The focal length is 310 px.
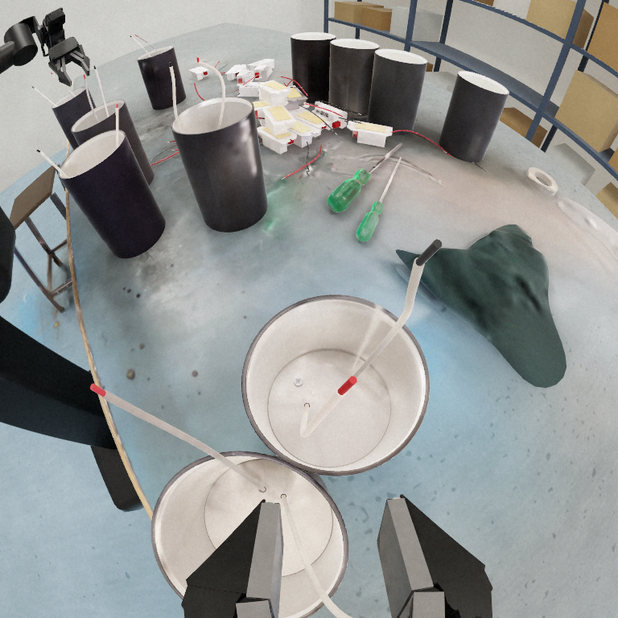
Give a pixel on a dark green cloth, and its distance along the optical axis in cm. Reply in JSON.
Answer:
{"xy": [501, 283], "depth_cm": 35.4}

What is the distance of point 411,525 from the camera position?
0.07 meters

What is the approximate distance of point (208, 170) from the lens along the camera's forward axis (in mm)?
332

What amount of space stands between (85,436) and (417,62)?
1.26m

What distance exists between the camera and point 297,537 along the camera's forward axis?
0.14m

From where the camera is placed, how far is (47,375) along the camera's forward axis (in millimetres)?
508

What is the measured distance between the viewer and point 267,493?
0.20 meters

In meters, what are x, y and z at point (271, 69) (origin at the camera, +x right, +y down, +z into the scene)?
(-0.115, -0.739, 0.757)

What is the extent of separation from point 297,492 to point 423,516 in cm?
15.0

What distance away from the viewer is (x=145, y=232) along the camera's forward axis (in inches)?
15.75

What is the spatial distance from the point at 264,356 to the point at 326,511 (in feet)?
0.41

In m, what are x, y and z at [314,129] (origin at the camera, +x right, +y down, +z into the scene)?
(0.010, -0.338, 0.521)

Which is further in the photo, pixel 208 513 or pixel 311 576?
pixel 208 513

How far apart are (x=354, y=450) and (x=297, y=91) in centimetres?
67.8

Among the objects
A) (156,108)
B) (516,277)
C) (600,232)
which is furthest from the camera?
(156,108)

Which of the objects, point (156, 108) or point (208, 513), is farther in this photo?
point (156, 108)

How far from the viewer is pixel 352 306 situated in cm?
19.3

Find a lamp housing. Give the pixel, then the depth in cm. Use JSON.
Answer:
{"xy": [230, 179], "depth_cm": 35.2}

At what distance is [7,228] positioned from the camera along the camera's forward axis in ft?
1.01

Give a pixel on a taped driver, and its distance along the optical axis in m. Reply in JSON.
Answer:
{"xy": [273, 115], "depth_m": 0.500}
